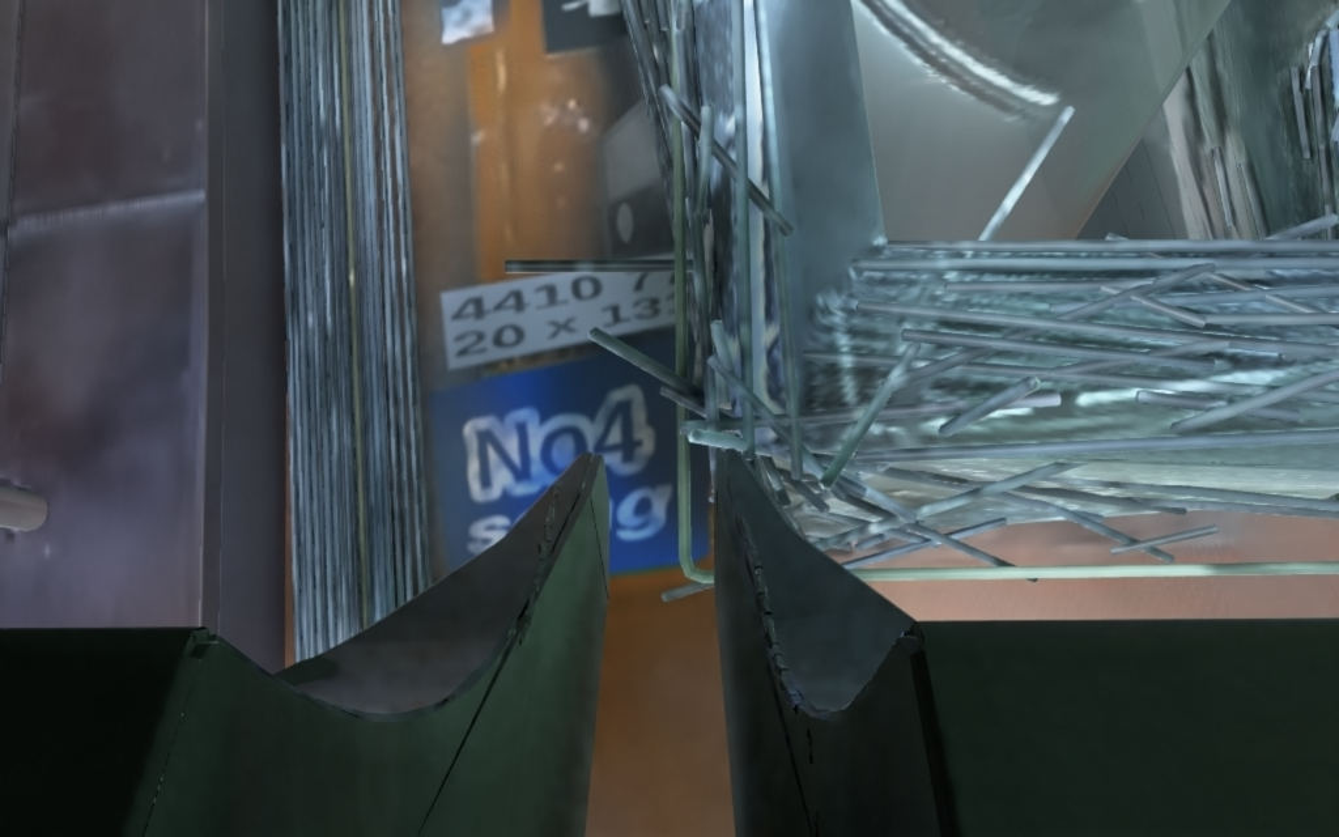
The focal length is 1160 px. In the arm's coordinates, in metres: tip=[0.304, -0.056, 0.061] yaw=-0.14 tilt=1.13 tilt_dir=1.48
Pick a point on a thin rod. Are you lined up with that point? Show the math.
Thin rod: at (344, 323)
Where the gripper would land if lowered straight down: (688, 482)
Gap right in the picture ≈ -0.140 m
Gap up in the picture ≈ 0.086 m
Picture right, in the arm's axes = (cos(yaw), sin(yaw)) = (cos(-0.14), sin(-0.14)) = (0.990, -0.140)
Picture up, in the arm's axes = (-sin(yaw), cos(yaw)) = (0.140, 0.990)
Move = gap right × picture right + gap up × picture up = -0.140 × (0.990, -0.140) + 0.086 × (0.140, 0.990) = (-0.127, 0.105) m
Goal = tip + move = (0.304, -0.056) + (-0.127, 0.105) = (0.177, 0.049) m
Length of the move = √((-0.127)² + 0.105²) = 0.165 m
Lined up (within 0.02 m)? 0.165 ≥ 0.02, so no
